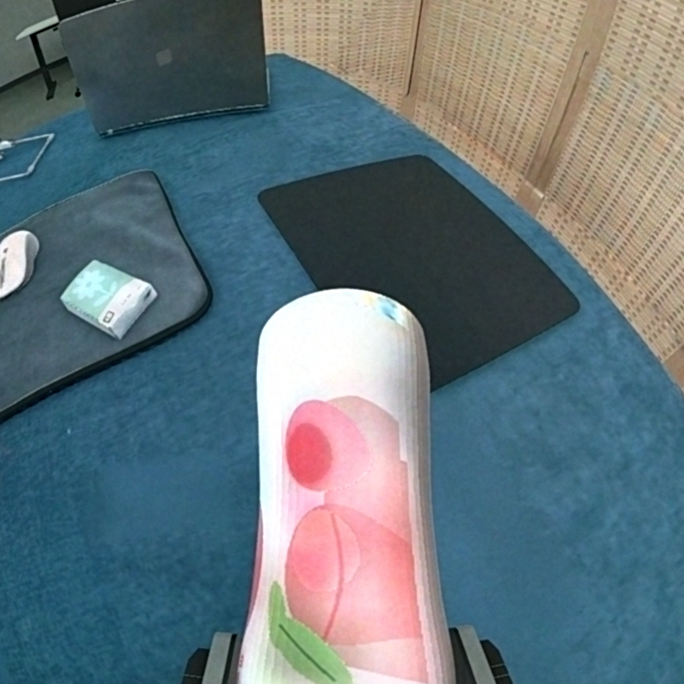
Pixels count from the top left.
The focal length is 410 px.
A straight line from the spot at pixel x=33, y=336 to the grey laptop at x=197, y=48 would be 0.446 metres long.
The direct distance between the grey cloth at x=125, y=228 and the spot at pixel x=131, y=569 works out to 0.340 metres.
In camera coordinates, the grey laptop at x=197, y=48 has a depth of 0.448 metres.
Taking depth into account, the white computer mouse at x=14, y=266 and the spot at pixel x=207, y=182 are 0.245 metres apart.
The z-distance from the camera to the white computer mouse at x=14, y=266 is 0.330 metres.
